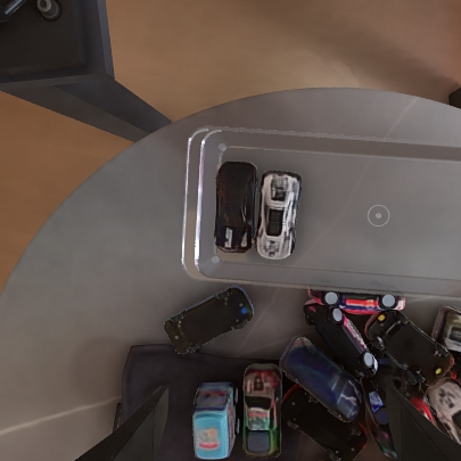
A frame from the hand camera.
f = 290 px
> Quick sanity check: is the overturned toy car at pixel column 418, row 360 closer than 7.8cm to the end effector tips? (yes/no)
no
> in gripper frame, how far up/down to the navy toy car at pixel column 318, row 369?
2.3cm down
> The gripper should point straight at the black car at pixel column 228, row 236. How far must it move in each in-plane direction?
3.5cm to the left; 7.2cm up
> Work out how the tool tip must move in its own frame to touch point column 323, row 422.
3.6cm to the right; 6.7cm down; 10.4cm forward
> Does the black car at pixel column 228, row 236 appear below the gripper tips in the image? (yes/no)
no
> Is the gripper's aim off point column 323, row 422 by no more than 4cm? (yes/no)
no
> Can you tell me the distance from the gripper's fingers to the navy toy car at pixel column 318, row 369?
around 10.0cm
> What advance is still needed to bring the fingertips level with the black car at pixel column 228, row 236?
around 9.4cm
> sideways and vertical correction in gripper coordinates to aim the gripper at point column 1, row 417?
22.8cm to the left; 7.9cm down
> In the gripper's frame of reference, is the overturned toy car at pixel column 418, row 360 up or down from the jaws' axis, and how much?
1.9cm down
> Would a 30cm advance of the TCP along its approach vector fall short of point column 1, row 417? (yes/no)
no
